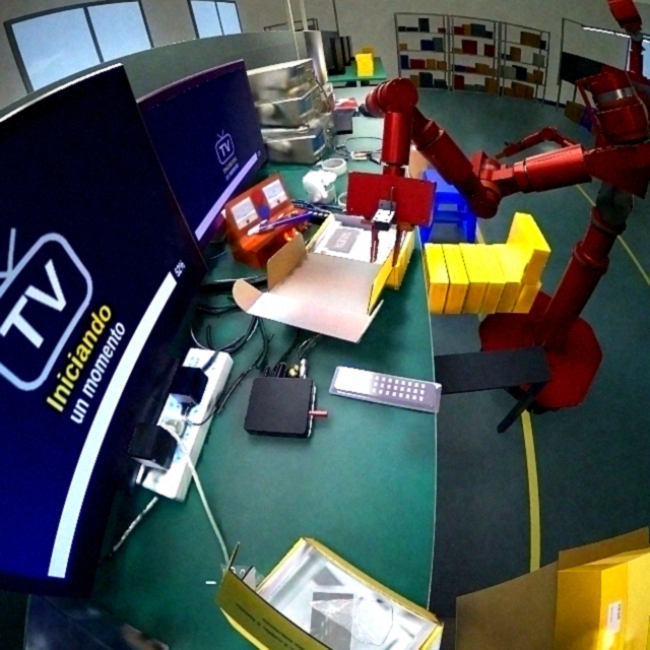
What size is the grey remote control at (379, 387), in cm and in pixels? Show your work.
Real span ≈ 18.5 cm
Endpoints: (332, 380), (439, 398)
Span in pixels = √((439 - 332)² + (398 - 380)²) = 109 px
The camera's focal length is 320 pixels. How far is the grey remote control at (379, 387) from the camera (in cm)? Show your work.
Distance from the camera = focal length · real span / span in pixels = 320 · 18.5 / 109 = 54.3 cm
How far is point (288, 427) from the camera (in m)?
0.492
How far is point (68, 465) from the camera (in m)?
0.311
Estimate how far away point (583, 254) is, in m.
0.788
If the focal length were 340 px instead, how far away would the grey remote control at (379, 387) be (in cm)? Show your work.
Distance from the camera = focal length · real span / span in pixels = 340 · 18.5 / 109 = 57.7 cm
